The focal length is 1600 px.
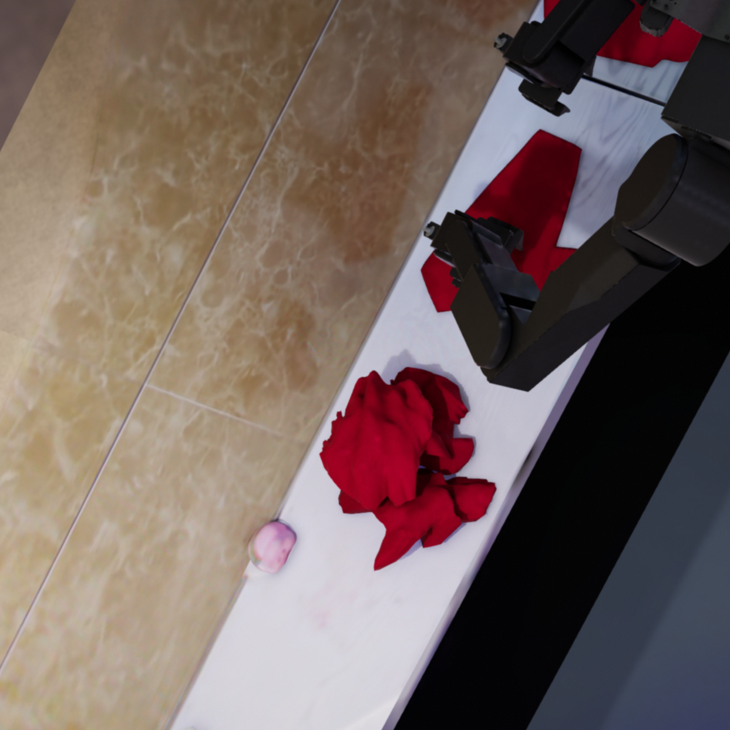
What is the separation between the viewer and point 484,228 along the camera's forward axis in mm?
2325

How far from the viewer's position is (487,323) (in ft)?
6.918

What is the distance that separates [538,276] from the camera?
8.236ft

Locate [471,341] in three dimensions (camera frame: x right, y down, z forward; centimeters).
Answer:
(14.2, -3.1, 213.9)

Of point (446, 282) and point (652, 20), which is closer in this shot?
point (652, 20)

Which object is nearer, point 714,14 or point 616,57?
point 714,14

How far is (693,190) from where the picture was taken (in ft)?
5.858

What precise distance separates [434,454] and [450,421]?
7.9 cm

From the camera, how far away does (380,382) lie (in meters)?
2.530

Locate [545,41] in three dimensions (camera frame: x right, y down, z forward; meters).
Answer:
(0.248, -0.444, 2.194)

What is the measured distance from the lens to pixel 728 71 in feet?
5.883

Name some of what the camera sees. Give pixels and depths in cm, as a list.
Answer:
- crumpled red cloth [392,433]: 246.5 cm

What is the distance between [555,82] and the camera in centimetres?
223.5

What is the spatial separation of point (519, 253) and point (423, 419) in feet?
1.021

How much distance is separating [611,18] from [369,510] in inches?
34.65

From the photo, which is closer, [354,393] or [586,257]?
[586,257]

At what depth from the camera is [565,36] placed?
7.169 ft

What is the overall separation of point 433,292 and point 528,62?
522 millimetres
